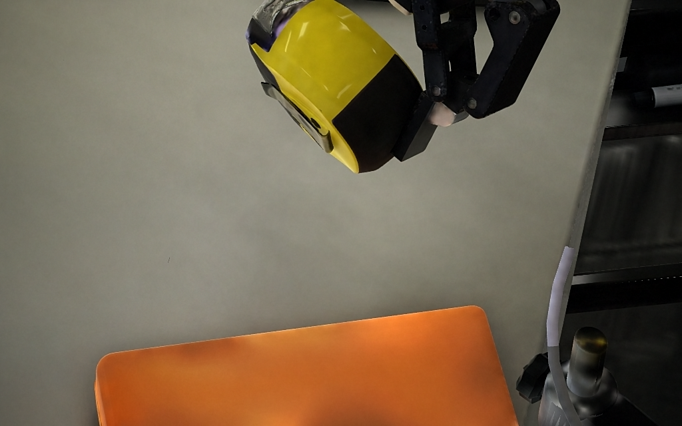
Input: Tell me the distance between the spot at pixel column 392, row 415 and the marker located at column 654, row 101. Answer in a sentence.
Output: That's roughly 0.947 meters.
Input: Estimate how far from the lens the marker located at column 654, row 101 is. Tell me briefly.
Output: Roughly 2.033 meters.
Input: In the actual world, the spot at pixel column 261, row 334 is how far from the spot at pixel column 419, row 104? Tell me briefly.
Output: About 0.134 meters, straight-line.
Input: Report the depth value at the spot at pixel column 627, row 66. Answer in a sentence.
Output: The camera is 2.033 meters from the spot at pixel column 627, row 66.
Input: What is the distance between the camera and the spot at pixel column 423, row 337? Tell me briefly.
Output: Approximately 1.164 meters.
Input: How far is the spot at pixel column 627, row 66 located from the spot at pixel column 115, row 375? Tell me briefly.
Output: Roughly 0.976 meters.
